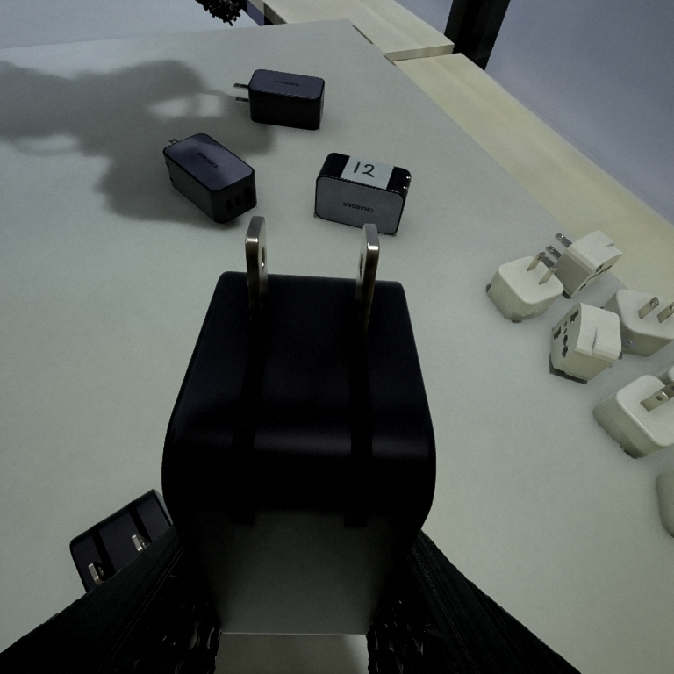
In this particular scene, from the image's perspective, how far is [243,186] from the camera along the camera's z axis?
1.002ft

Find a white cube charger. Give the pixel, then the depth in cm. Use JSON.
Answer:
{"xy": [648, 418], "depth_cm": 23.1}

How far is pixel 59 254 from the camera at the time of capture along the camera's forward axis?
0.941 ft

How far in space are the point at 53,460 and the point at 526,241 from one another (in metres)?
0.35

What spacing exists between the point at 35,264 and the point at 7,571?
18.7 centimetres

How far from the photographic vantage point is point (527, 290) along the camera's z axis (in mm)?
276

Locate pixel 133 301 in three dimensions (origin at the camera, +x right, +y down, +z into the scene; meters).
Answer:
(-0.131, -0.023, 0.271)

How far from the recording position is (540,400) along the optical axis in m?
0.26

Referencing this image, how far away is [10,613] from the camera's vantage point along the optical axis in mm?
178

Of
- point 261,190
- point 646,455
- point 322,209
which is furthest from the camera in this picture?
point 261,190

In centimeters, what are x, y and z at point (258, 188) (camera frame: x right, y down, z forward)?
(-6.4, -12.1, 34.3)

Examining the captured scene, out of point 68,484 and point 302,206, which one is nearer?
point 68,484

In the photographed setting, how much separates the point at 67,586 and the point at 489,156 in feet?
1.44

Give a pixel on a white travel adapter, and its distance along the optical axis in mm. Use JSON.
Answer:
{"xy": [592, 257], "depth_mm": 281}

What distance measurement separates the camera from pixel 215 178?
299 mm

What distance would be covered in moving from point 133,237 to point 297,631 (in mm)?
291

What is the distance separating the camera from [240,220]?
0.32 metres

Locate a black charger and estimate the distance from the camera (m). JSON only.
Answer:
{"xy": [303, 111], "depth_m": 0.379}

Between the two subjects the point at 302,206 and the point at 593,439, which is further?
the point at 302,206

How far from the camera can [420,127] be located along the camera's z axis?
0.41m
